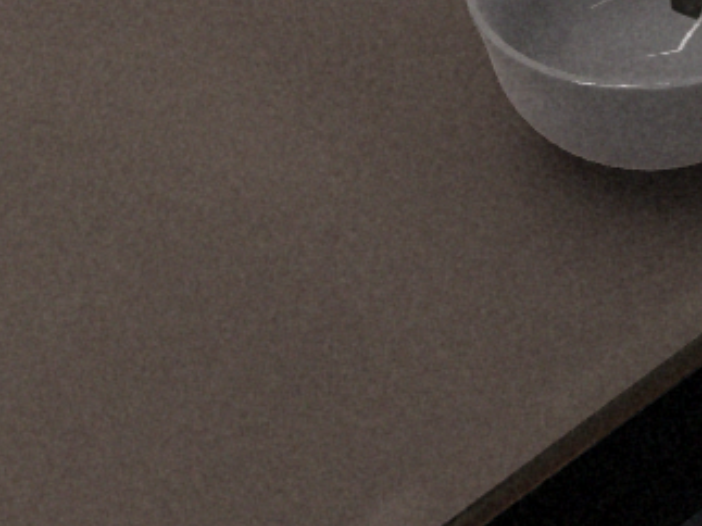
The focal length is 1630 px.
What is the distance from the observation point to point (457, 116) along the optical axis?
24.71 inches

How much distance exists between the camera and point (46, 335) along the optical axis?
57.9 cm

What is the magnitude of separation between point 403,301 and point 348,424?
5.5 cm

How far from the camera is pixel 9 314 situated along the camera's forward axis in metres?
0.590

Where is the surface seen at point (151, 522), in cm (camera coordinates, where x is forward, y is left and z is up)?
(51.6, 6.2, -8.1)

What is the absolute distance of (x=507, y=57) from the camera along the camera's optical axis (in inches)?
21.22

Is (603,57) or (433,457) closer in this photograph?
(433,457)

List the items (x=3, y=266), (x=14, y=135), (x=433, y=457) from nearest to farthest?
1. (x=433, y=457)
2. (x=3, y=266)
3. (x=14, y=135)

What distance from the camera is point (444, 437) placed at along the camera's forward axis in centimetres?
52.1

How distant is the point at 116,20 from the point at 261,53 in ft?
0.241

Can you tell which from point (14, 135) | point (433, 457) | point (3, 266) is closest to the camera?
point (433, 457)

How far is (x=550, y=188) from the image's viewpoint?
0.592 meters

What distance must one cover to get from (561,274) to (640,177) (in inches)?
2.18

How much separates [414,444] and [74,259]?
0.158 m

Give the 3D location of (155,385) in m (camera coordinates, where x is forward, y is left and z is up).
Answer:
(0.555, 0.066, -0.041)

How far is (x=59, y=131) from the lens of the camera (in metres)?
0.657

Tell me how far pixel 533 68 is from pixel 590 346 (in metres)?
0.094

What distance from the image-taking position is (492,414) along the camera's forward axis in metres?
0.525

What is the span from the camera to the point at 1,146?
2.152 ft

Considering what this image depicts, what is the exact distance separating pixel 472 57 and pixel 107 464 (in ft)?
0.744

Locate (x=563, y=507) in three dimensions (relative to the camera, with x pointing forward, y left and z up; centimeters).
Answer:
(75.0, -9.8, -11.2)

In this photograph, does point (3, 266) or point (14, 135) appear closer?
point (3, 266)
